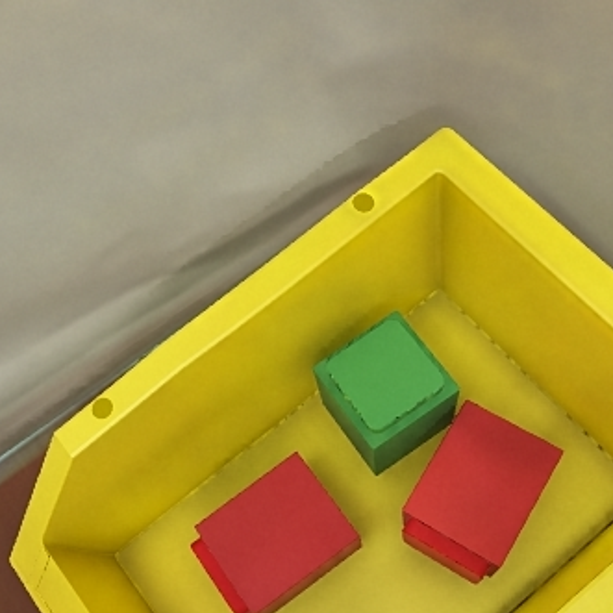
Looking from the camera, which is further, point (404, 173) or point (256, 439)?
point (256, 439)

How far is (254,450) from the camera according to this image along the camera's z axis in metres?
0.276

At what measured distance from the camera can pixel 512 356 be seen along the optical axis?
27.6cm

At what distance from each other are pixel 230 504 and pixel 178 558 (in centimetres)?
4.1

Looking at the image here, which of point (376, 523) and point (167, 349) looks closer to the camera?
point (167, 349)

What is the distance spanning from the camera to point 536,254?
210mm

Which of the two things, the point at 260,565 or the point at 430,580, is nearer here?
the point at 260,565

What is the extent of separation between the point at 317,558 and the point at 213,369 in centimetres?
6.2

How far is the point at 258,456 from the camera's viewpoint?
275 millimetres

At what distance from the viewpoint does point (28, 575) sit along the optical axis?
23.7 cm

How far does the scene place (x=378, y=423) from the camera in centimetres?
23.1

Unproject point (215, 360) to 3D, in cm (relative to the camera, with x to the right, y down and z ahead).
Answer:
(-2.4, 1.4, 21.6)

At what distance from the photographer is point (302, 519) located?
234 mm

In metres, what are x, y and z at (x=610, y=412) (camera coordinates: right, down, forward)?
(0.087, 0.030, 0.238)

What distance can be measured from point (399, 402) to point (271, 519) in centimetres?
5.0

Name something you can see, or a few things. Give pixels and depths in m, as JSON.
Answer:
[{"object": "green square block", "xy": [387, 386], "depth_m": 0.235}, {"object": "red block", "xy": [506, 465], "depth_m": 0.233}]

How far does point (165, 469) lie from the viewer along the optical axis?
24.4 cm

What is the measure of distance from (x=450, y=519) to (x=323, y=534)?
36 mm
